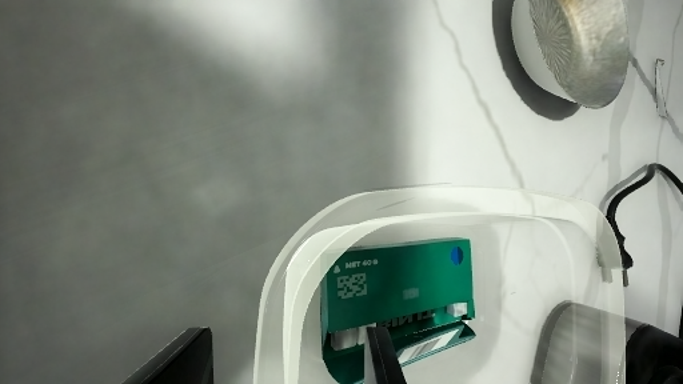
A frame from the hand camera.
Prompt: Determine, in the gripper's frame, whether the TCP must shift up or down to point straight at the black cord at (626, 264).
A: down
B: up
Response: A

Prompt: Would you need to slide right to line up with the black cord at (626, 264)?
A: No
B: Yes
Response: B

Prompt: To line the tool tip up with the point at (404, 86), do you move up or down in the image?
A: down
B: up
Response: B

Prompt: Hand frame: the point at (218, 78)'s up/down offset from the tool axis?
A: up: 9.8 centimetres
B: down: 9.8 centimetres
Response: A

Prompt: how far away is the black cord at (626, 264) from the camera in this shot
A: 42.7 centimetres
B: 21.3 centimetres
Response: B

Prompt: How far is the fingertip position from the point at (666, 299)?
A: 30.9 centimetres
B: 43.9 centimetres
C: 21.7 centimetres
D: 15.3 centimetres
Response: B

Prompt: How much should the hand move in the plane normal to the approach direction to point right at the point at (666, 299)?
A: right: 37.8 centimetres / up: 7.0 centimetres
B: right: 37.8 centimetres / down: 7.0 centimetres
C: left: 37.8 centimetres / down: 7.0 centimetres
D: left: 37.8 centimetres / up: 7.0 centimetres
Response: B

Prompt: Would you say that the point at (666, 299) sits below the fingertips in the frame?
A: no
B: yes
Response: A

